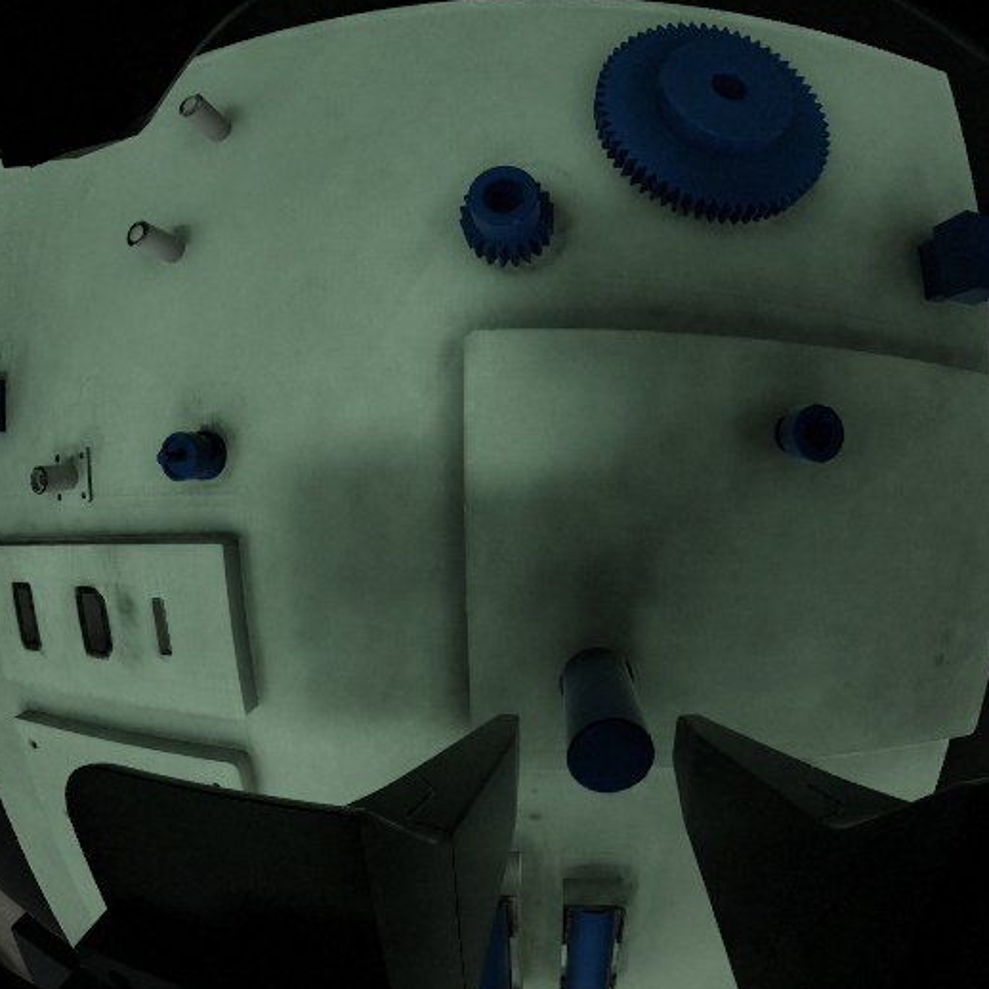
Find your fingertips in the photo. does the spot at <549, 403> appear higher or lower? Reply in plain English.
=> In the photo, the spot at <549, 403> appears higher than the fingertips.
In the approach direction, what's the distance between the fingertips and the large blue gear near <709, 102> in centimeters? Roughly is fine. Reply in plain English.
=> To be level with the large blue gear near <709, 102>, the gripper must still advance 2 centimeters.
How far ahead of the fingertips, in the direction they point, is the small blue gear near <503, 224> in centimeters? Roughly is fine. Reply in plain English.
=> Counting only the direction the gripper points, the small blue gear near <503, 224> is ahead of the jaw tips by 2 centimeters.
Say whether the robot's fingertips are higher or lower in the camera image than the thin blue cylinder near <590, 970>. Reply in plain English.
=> In the camera image, the robot's fingertips appear higher than the thin blue cylinder near <590, 970>.
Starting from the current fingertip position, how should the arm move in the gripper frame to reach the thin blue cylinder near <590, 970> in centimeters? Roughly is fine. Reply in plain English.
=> Using the gripper's own axes, the move from the fingertips to the thin blue cylinder near <590, 970> is 0 centimeters to the right, 10 centimeters down and 3 centimeters forward.
